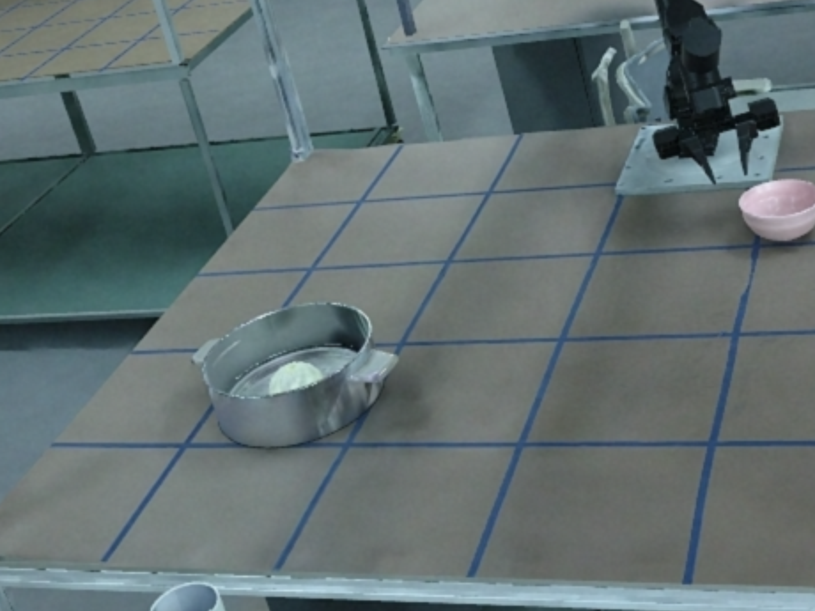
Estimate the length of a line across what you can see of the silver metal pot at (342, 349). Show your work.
Physical span ≈ 22.9 cm
Edge pixels: (214, 409), (373, 342)
Apparent span = √((373 − 214)² + (409 − 342)²) = 173 px
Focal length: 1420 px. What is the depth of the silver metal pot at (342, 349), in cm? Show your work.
Distance from the camera = focal length × physical span / apparent span = 1420 × 22.9 / 173 = 188.0 cm
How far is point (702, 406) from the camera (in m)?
1.750
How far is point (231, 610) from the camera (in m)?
2.902
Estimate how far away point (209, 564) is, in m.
1.677
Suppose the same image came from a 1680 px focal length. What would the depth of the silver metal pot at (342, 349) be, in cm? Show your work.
Distance from the camera = focal length × physical span / apparent span = 1680 × 22.9 / 173 = 222.4 cm
